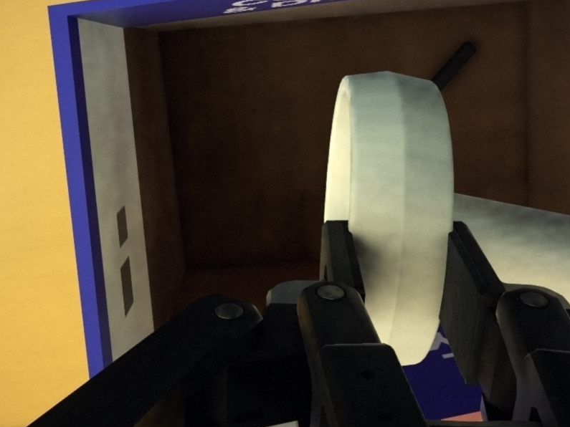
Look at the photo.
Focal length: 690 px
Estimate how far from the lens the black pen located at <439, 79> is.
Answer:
16.7 inches
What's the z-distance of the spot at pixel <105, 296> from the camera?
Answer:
9.1 inches
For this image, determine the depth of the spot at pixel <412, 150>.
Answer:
6.4 inches
